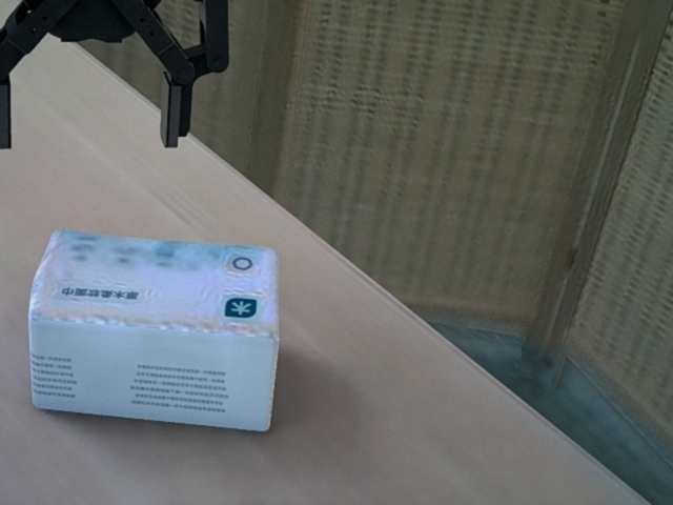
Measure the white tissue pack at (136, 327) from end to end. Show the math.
True size: about 14.5 cm
Endpoints: (28, 318), (278, 340)
Size in pixels = sqrt((278 - 28)^2 + (340 - 318)^2) = 251 px
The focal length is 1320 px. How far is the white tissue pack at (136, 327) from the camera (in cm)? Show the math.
Distance = focal length * true size / size in pixels = 1320 * 14.5 / 251 = 76.3 cm
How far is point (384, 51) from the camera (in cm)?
178.3
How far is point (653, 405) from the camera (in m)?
1.861
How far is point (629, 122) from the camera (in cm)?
175.5
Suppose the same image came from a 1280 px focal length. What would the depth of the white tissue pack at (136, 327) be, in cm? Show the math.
Distance = focal length * true size / size in pixels = 1280 * 14.5 / 251 = 73.9 cm
